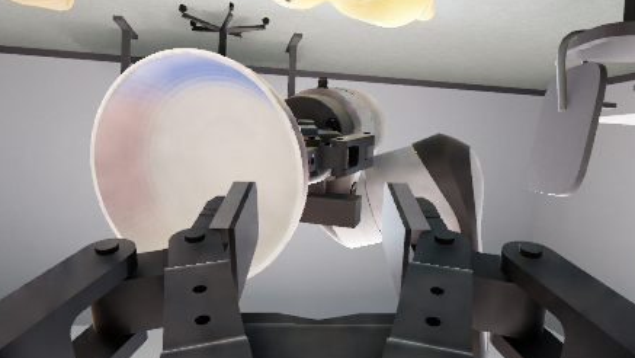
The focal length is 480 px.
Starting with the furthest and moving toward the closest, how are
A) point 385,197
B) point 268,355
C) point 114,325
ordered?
point 385,197 > point 114,325 > point 268,355

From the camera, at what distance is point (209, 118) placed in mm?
281

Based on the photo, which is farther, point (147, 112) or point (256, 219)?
point (147, 112)

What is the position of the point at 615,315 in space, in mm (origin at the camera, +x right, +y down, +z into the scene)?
(54, 25, 86)

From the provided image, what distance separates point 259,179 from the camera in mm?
280

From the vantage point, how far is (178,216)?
291mm

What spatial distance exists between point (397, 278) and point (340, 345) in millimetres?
54

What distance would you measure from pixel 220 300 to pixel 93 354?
0.043 m

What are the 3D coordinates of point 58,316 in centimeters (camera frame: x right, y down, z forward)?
(-4.7, 2.5, 8.8)

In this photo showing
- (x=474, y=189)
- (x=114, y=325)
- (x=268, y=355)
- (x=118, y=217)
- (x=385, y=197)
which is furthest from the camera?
(x=474, y=189)

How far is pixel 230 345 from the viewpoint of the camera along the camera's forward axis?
0.067m

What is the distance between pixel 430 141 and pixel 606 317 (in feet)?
1.377

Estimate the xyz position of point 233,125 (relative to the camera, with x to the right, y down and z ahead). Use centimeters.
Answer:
(-4.9, -3.1, 27.9)

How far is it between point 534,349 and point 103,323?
96mm

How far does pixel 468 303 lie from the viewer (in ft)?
0.265

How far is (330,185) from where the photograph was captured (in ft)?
1.497

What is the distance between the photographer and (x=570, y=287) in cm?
9.4

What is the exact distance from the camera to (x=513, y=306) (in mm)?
106

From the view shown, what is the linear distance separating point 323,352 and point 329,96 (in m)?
0.375

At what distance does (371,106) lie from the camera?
1.675 feet

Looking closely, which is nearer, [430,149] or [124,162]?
[124,162]

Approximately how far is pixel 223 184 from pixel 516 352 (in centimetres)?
21.1

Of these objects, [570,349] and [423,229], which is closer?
[570,349]
